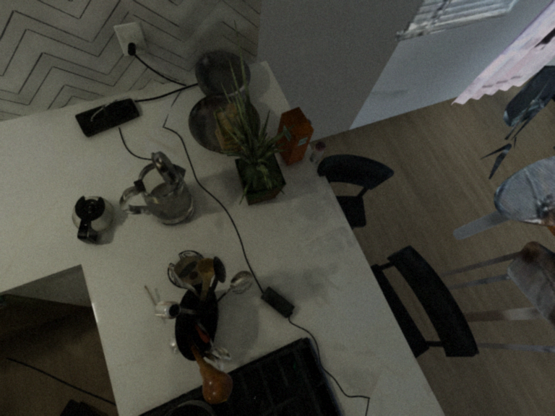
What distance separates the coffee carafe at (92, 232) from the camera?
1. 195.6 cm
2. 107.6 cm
2. 107.6 cm
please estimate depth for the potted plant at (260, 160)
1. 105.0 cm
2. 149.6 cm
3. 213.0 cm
1. 105.0 cm
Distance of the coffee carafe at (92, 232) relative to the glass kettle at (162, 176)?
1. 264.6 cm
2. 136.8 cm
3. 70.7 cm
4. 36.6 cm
4. 36.6 cm
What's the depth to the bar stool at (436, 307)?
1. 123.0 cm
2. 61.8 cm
1. 123.0 cm
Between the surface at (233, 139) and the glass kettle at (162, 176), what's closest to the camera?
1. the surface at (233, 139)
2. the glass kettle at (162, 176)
2. the glass kettle at (162, 176)
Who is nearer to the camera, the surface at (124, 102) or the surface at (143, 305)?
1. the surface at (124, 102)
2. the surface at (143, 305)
2. the surface at (143, 305)
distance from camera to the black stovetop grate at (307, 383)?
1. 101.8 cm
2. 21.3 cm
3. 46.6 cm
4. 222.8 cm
1. 101.8 cm
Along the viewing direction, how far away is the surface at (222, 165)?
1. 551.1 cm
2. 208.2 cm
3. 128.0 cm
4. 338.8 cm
3. 128.0 cm
